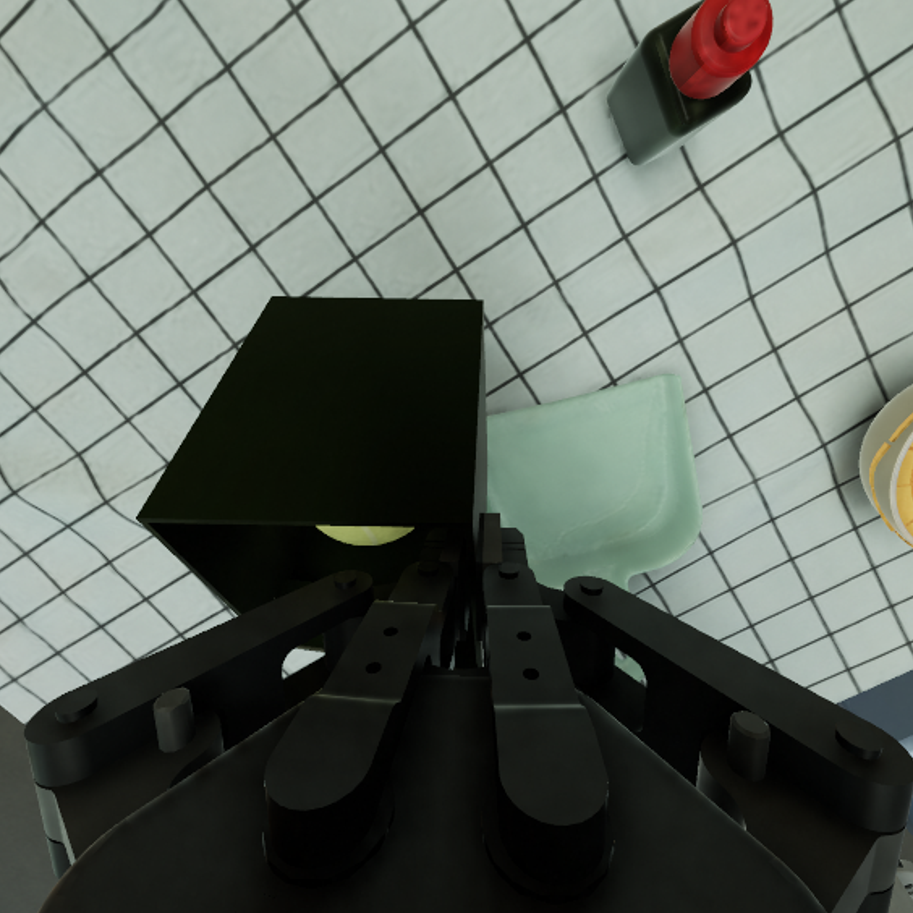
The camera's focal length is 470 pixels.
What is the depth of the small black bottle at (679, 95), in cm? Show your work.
Real span ≈ 4.5 cm
Endpoints: (644, 36), (700, 130)
Span in pixels = √((700 − 644)² + (130 − 36)²) = 109 px
Depth = focal length × real span ÷ span in pixels = 470 × 4.5 ÷ 109 = 19.4 cm
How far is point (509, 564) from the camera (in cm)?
11.1
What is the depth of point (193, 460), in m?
0.128
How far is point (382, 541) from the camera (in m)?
0.193
